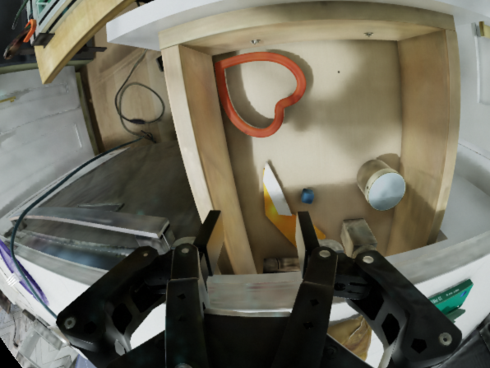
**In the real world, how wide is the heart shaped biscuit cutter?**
about 97 mm

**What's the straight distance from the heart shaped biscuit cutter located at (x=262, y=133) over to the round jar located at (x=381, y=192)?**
about 165 mm

